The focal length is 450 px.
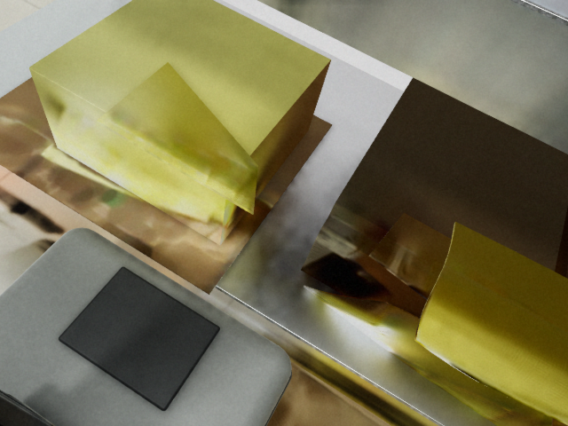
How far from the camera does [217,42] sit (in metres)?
0.82

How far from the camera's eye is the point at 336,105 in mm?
1088

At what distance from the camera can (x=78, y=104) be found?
71.3 centimetres

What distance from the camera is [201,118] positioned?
0.70 m

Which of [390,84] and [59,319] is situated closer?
[59,319]

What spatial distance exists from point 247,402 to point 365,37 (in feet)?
1.90

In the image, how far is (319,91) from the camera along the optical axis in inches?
35.75

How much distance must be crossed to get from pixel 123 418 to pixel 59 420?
8.6cm

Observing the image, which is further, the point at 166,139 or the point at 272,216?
the point at 272,216

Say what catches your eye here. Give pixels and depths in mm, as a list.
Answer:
- flat brown board [195,259]: 798 mm

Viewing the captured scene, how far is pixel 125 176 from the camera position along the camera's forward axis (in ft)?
2.66

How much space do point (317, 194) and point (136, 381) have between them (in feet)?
1.59

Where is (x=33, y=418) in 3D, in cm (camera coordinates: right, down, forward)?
(-21.9, 18.0, 39.1)

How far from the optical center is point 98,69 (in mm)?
733

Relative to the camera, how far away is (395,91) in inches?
45.47

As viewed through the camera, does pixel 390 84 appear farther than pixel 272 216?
Yes

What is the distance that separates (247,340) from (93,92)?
1.527ft

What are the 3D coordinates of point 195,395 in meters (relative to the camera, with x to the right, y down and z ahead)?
(-0.133, 0.275, 0.678)
